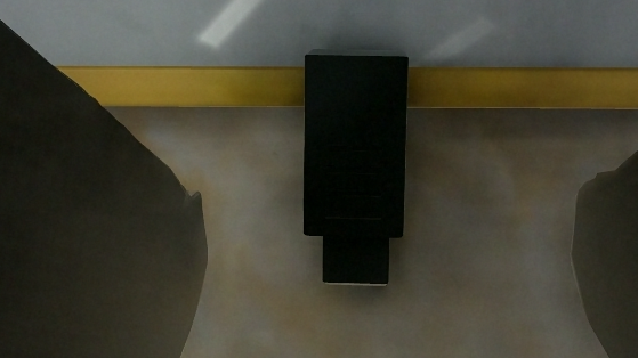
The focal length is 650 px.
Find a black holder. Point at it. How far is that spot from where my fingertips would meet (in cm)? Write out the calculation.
Where the fingertips would meet: pixel (398, 175), depth ≈ 8.0 cm
Black holder: pixel (368, 152), depth ≈ 8.2 cm
Forward = object depth − fingertip depth = 8.2 − 8.0 = 0.2 cm
Right of the fingertips ≈ -0.4 cm
Down from the fingertips ≈ -0.3 cm
Total distance = √(forward² + right² + down²) = √(0.2² + (-0.4)² + (-0.3)²) = 0.5 cm
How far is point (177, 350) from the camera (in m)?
0.07
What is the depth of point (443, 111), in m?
0.12
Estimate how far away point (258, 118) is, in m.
0.12
